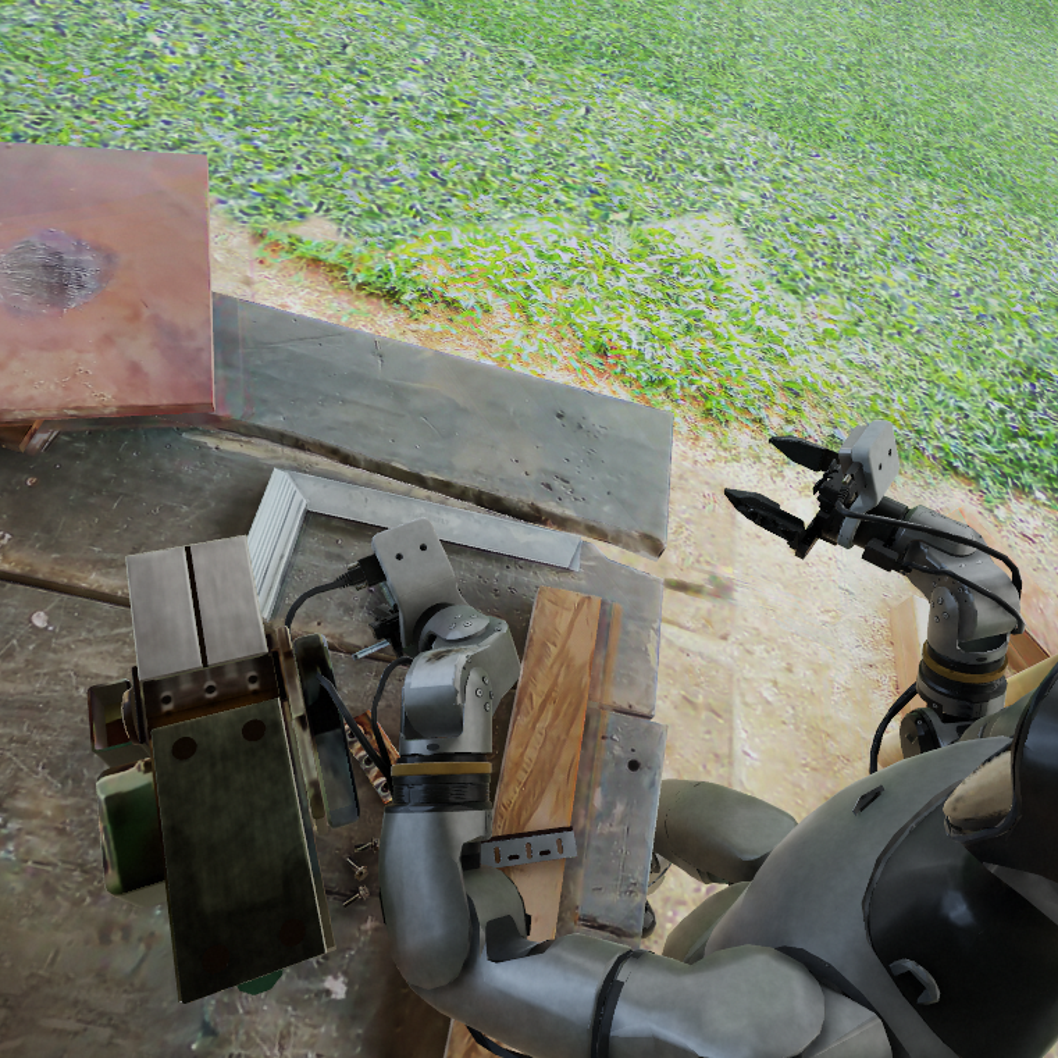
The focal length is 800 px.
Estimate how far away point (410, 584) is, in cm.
61.0
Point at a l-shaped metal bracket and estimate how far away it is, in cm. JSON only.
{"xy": [369, 506], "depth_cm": 77.3}
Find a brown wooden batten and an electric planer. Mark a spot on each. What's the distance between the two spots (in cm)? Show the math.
Brown wooden batten: at (559, 644), depth ≈ 72.3 cm
Electric planer: at (202, 654), depth ≈ 51.6 cm
Gap across the image ≈ 23.0 cm
Depth gap = 72.3 − 51.6 = 20.7 cm
Straight-line distance = √(gap across the image² + depth gap²) = √(23.0² + 20.7²) = 30.9 cm
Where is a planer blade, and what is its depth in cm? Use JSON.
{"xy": [508, 854], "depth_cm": 61.9}
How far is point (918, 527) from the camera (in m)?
0.589
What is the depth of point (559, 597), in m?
0.747
